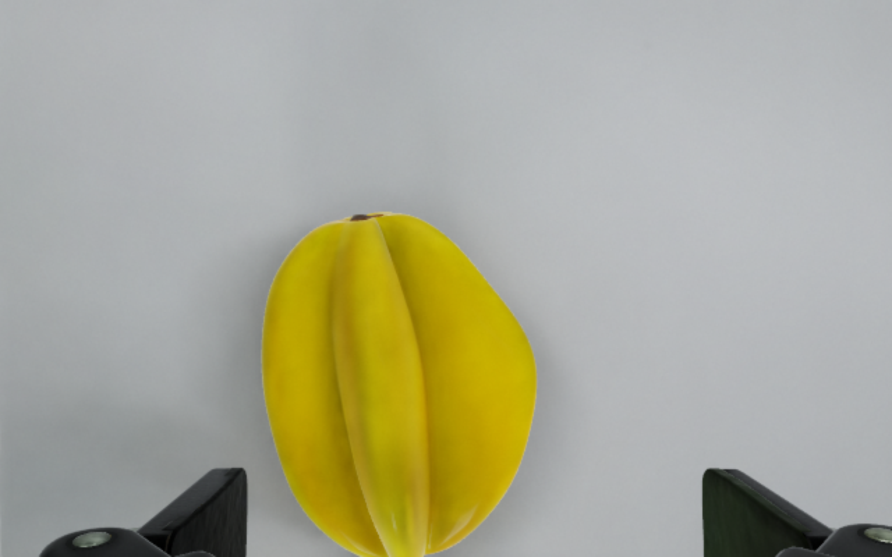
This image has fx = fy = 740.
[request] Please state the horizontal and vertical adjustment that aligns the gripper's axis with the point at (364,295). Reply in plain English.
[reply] To center the point at (364,295) on the tool axis, the gripper moves 2.6cm left and 4.1cm up.
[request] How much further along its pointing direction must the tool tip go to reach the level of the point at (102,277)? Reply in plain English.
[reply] It's 10.0cm.
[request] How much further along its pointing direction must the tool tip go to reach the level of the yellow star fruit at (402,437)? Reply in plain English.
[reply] It's 3.6cm.
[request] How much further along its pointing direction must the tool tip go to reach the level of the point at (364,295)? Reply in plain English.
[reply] It's 3.5cm.
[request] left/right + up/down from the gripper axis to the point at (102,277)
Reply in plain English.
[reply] To center the point at (102,277) on the tool axis, the gripper moves 12.2cm left and 4.5cm up.
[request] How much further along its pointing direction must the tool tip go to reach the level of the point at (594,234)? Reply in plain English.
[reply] It's 10.3cm.
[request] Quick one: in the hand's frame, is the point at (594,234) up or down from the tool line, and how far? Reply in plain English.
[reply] For the arm to point straight at the point at (594,234), its up/down shift in the gripper frame is 5.9cm up.
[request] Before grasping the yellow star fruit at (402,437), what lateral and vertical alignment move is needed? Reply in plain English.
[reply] Move 1.7cm left and 0.5cm up to align with the yellow star fruit at (402,437).
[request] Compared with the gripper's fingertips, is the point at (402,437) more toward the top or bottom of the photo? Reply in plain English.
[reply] The point at (402,437) is nearer the top of the photo than the gripper's fingertips.
